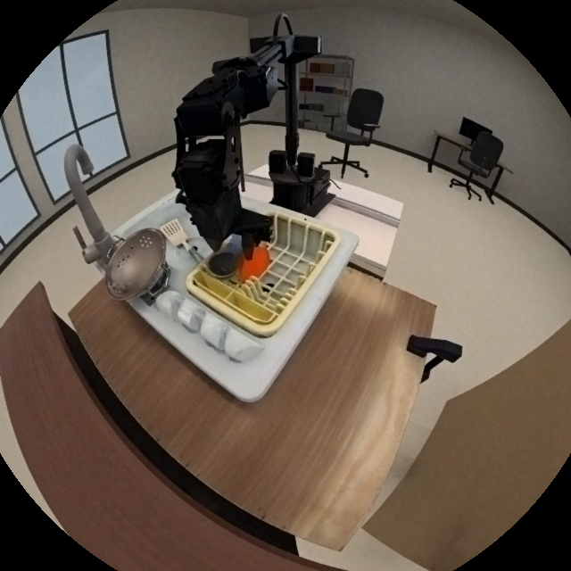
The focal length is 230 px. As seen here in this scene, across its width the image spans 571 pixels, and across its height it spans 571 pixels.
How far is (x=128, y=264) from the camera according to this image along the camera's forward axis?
259mm

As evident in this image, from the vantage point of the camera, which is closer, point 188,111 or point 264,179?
point 188,111

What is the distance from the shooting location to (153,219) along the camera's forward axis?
1.268 ft

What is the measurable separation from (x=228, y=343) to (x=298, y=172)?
40.0 cm

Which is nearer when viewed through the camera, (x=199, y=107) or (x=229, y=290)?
(x=199, y=107)

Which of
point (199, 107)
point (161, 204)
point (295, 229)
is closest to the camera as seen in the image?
point (199, 107)

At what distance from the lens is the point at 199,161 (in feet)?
0.456

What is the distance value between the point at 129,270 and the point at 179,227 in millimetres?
179

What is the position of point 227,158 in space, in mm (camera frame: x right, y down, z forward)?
(-42, -93, 145)

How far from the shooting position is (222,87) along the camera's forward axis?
0.390 feet

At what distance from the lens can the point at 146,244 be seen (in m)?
0.264

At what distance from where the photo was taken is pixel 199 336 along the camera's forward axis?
211mm

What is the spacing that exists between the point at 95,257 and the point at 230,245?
0.207 m

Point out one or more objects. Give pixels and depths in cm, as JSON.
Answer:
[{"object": "spatula", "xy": [177, 236], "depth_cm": 40.2}, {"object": "yellow dish rack", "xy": [245, 315], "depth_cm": 22.4}, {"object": "metal colander", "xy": [144, 268], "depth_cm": 26.4}, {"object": "blue handled scoop", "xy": [227, 267], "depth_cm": 27.5}]

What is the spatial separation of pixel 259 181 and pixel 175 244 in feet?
1.372

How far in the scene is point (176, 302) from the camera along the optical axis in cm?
22.3

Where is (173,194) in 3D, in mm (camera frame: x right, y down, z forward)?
(-232, -188, 409)

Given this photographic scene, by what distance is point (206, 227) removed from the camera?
0.194m
